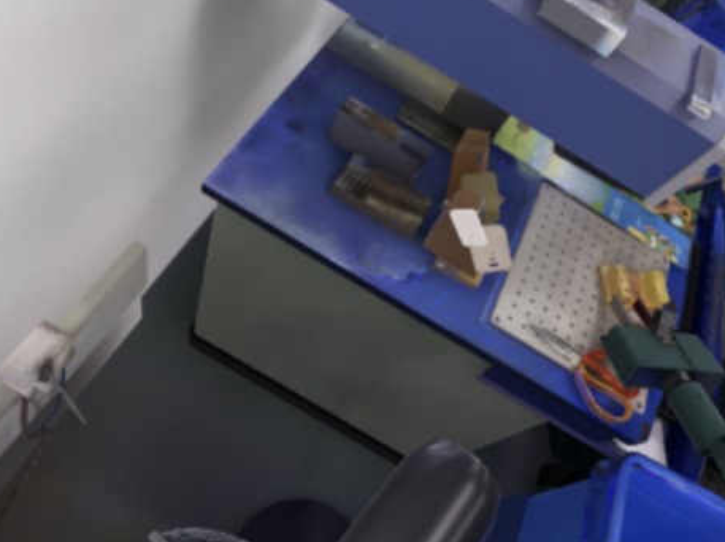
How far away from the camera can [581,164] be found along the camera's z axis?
105.4 centimetres

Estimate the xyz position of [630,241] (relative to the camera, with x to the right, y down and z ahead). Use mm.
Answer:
(472, -53, 1010)

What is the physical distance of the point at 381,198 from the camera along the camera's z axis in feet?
2.84

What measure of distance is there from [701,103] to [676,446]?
62.3cm

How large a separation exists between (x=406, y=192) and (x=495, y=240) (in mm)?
165

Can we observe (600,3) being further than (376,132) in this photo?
No

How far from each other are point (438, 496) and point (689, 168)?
0.45 m

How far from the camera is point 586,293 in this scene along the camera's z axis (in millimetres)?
930

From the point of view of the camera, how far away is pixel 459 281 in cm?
87.5

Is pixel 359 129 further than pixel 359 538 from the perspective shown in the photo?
Yes

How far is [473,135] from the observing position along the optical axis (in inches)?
33.68

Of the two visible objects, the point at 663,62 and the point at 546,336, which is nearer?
the point at 663,62

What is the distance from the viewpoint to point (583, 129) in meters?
0.67

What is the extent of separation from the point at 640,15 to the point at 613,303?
0.43 m

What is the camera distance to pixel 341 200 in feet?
2.88

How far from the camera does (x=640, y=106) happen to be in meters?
0.62

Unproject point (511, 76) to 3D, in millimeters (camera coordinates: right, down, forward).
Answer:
(173, -226, 660)
